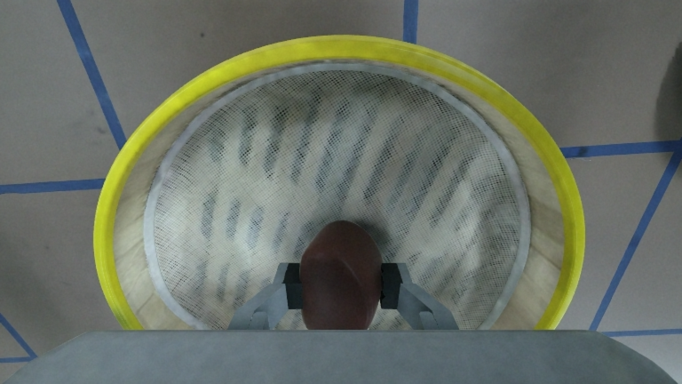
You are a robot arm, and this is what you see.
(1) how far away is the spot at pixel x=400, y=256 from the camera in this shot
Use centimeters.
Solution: around 15.0 cm
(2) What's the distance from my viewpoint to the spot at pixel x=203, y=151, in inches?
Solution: around 4.9 in
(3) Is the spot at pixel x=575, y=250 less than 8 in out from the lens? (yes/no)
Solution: yes
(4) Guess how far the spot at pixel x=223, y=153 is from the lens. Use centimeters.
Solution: around 12.5 cm
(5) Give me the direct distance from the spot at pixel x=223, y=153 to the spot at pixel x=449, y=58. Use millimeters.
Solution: around 110 mm
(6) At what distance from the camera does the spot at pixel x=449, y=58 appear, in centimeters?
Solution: around 7.8 cm
